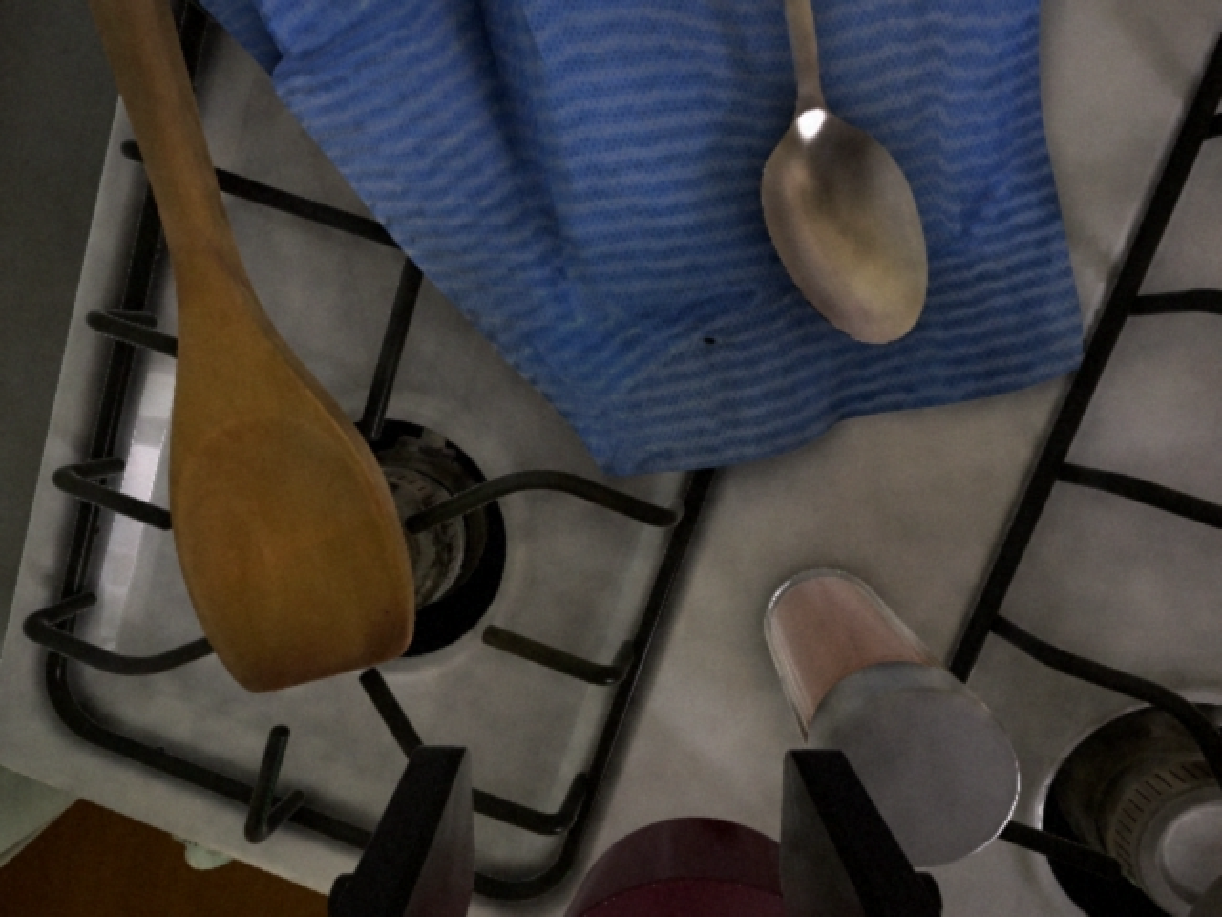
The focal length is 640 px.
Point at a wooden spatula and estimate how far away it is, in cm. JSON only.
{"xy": [338, 598], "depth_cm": 20.7}
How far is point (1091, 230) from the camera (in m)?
0.208
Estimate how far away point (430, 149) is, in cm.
18.9
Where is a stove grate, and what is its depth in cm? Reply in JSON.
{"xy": [1054, 469], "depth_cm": 21.6}
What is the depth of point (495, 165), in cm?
19.2
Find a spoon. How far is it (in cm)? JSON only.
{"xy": [846, 190], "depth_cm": 18.0}
